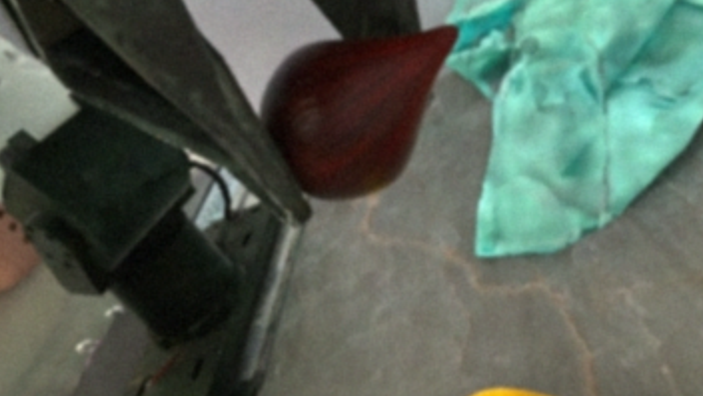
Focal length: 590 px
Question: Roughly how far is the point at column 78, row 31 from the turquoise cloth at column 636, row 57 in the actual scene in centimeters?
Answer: 30.1 centimeters

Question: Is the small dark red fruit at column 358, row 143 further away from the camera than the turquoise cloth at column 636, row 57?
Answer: No

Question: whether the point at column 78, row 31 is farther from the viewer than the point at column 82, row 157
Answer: No

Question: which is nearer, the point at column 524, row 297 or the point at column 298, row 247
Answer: The point at column 524, row 297

